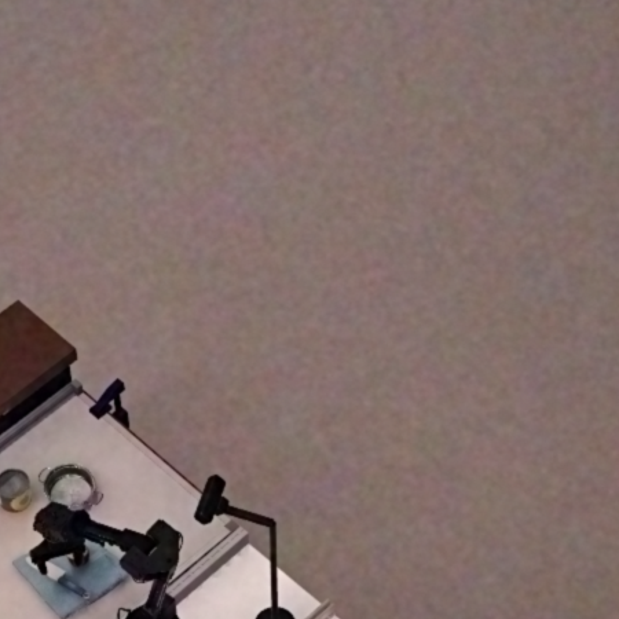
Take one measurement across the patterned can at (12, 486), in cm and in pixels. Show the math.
Actual size ≈ 8.3 cm
Endpoints: (4, 470), (23, 510)
Size in the image = √((23 - 4)² + (510 - 470)²) = 44 px
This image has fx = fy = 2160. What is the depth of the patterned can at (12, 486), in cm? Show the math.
Depth = focal length × actual size / size in the image = 2160 × 8.3 / 44 = 407.5 cm
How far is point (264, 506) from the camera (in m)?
4.91
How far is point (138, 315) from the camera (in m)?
5.25
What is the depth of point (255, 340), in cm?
518.8
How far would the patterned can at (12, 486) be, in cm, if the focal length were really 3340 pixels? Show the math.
Depth = focal length × actual size / size in the image = 3340 × 8.3 / 44 = 630.0 cm
